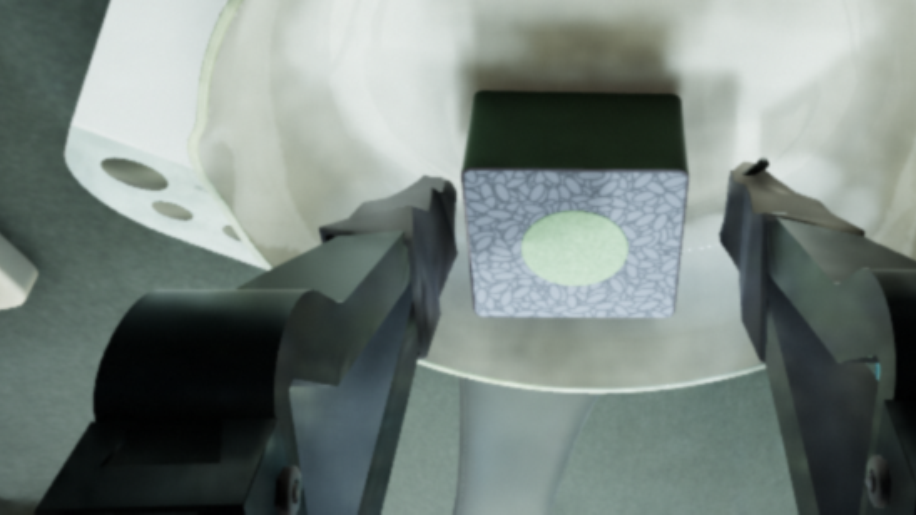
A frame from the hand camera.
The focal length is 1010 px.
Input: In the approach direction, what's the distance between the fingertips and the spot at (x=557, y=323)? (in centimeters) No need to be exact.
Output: 1 cm.
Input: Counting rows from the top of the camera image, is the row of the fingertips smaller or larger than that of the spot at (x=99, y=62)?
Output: Larger.
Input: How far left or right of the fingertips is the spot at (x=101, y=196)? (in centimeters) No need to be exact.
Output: 11 cm left.
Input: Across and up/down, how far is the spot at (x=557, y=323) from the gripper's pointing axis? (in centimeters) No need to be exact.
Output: 1 cm left, 3 cm down.
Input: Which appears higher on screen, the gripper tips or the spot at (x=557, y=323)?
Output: The gripper tips.
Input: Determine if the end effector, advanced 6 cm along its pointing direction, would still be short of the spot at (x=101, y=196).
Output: Nope.
